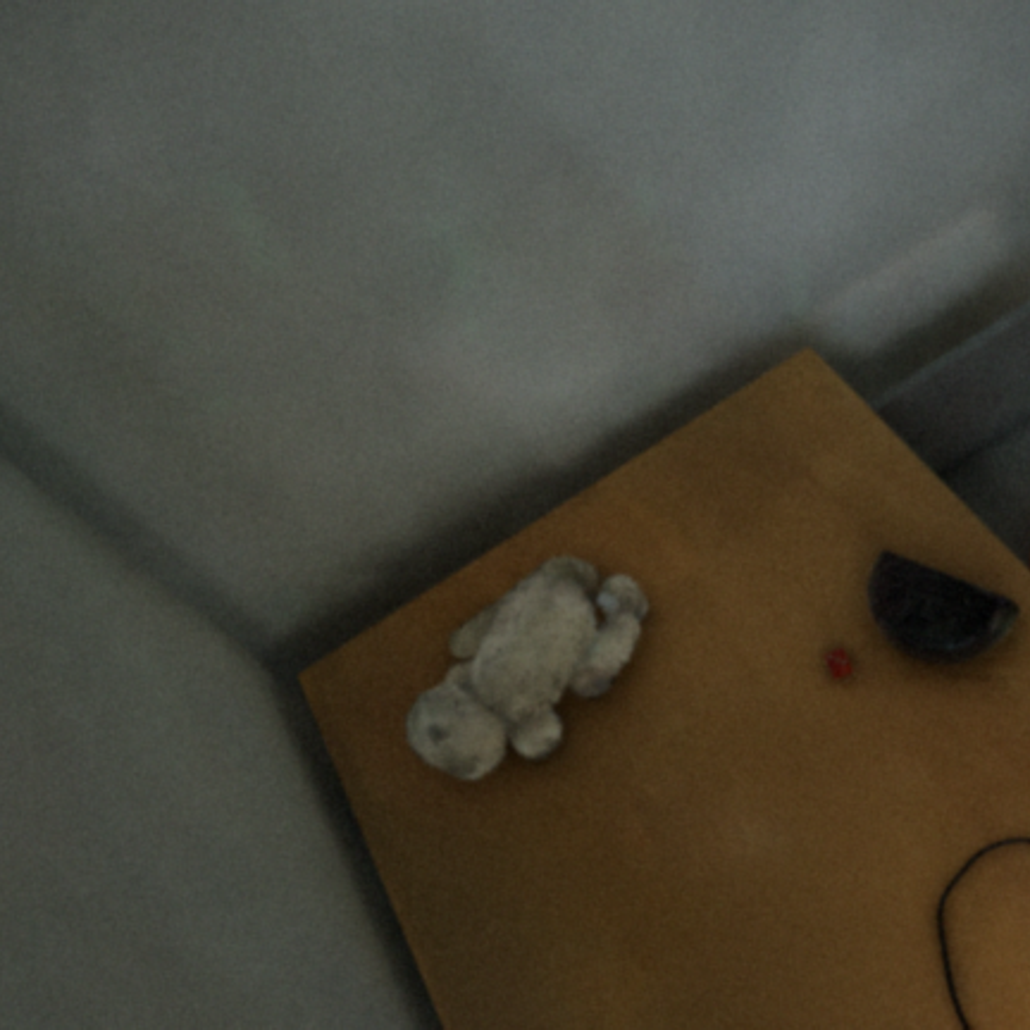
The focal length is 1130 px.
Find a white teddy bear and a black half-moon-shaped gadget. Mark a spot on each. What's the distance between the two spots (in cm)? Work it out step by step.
White teddy bear: at (556, 604), depth ≈ 77.7 cm
Black half-moon-shaped gadget: at (947, 621), depth ≈ 73.9 cm
Offset in the image plane ≈ 25.9 cm
Depth offset = 77.7 - 73.9 = 3.8 cm
Straight-line distance = sqrt(offset in the image plane^2 + depth offset^2) = sqrt(25.9^2 + 3.8^2) = 26.2 cm
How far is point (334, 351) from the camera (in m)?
0.781
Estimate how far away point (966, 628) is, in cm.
73.5
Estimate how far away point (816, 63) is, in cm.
80.7
